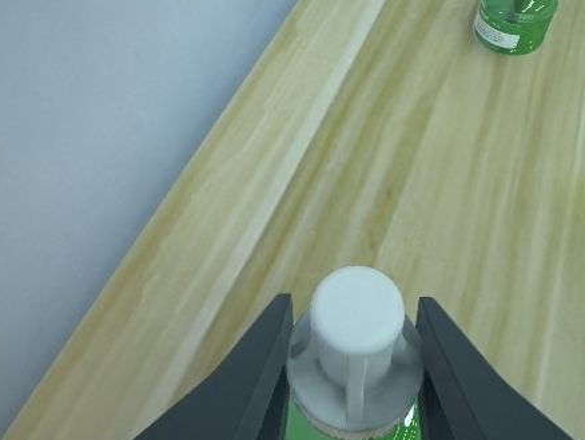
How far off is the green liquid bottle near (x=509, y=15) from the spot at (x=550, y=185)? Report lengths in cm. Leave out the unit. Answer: 10.8
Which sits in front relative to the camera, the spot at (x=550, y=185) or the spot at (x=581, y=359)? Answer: spot at (x=581, y=359)
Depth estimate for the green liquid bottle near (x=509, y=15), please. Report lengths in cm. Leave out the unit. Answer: 28.8
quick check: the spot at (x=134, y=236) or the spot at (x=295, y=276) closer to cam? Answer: spot at (x=295, y=276)
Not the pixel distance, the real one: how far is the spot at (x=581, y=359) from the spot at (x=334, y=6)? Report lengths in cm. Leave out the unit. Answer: 27.1
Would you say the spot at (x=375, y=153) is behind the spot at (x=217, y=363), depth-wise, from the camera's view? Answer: yep
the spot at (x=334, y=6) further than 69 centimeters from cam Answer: nope
